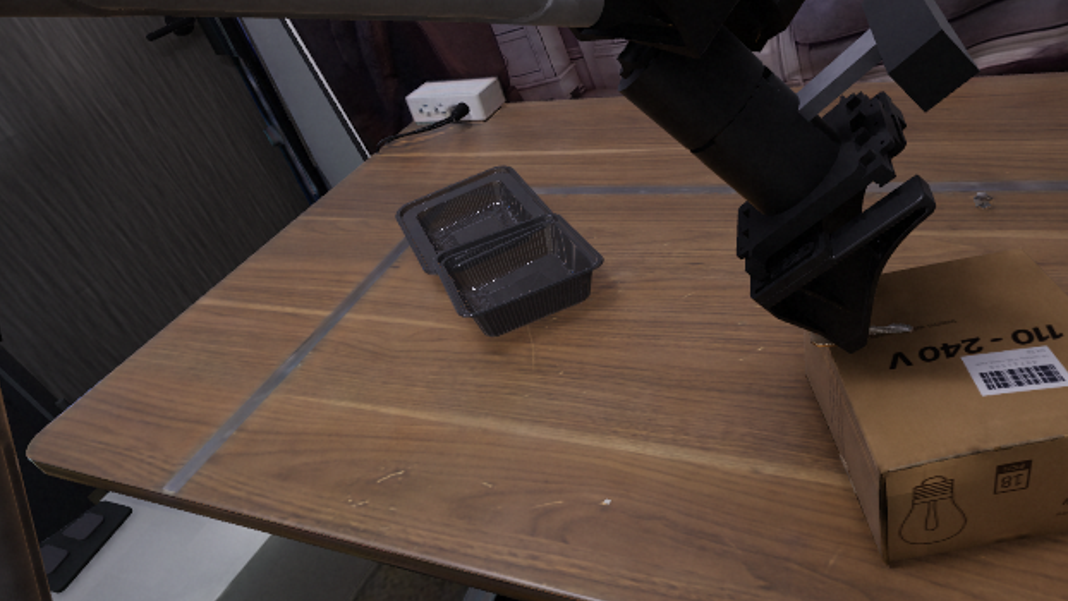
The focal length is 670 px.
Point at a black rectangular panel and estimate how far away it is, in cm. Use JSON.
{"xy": [64, 565], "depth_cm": 124.2}
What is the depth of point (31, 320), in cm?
160.1
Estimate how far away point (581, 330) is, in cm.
60.6
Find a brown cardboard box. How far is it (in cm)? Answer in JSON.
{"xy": [933, 421], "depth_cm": 35.5}
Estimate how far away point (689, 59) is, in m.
0.30
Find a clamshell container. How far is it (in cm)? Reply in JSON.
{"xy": [514, 275], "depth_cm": 69.5}
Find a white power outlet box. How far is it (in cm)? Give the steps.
Pixel: (426, 103)
Edge pixels: (407, 104), (504, 98)
Apparent size = √((504 - 407)² + (104 - 98)²) = 97 px
Real size ≈ 15.7 cm
Distance from the camera = focal length × real size / apparent size = 670 × 15.7 / 97 = 108.4 cm
